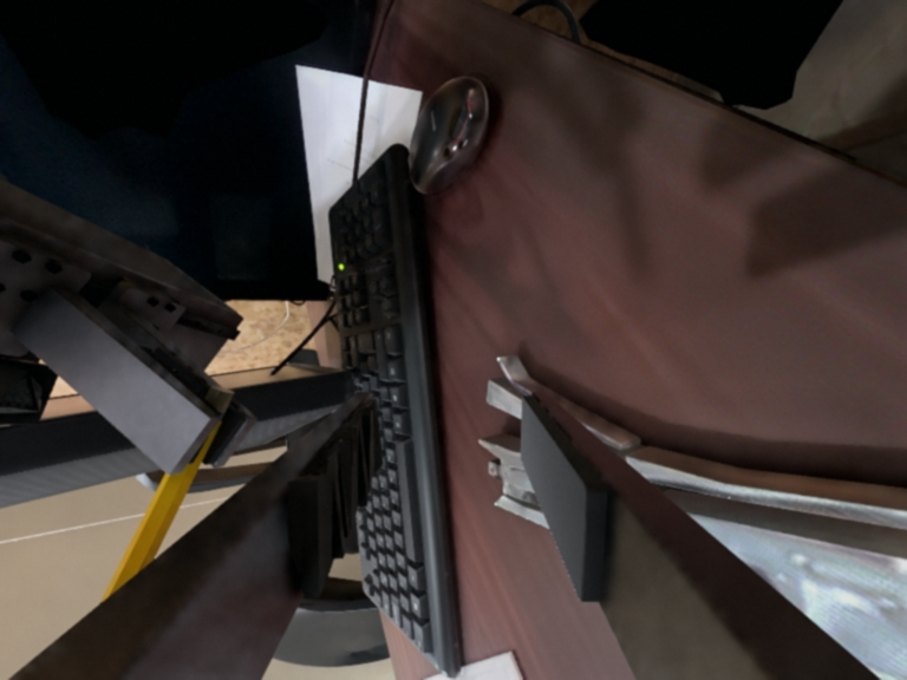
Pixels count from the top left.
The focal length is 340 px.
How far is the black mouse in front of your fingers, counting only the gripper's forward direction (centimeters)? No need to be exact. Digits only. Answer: 14
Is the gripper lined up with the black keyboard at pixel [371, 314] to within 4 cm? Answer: Nope
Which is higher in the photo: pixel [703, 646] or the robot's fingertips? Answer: The robot's fingertips
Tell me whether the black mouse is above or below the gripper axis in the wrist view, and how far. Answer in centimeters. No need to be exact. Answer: up 14
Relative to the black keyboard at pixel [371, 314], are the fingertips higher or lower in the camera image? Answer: Lower
